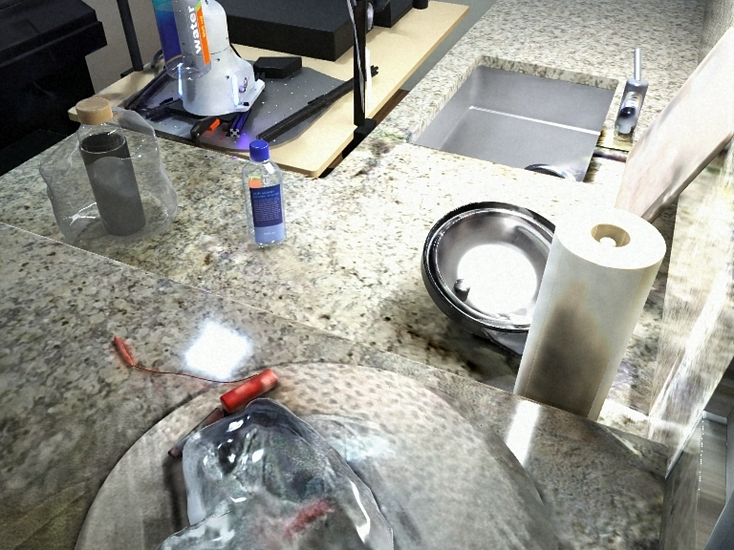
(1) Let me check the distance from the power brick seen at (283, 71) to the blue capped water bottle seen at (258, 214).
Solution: 79.8cm
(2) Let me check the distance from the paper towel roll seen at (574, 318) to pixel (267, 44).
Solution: 150.1cm
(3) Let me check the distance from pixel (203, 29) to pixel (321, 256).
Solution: 39.9cm
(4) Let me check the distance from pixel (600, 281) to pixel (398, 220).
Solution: 56.9cm
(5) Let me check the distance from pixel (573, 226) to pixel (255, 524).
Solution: 42.0cm
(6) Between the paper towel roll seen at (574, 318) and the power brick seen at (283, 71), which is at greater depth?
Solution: the power brick
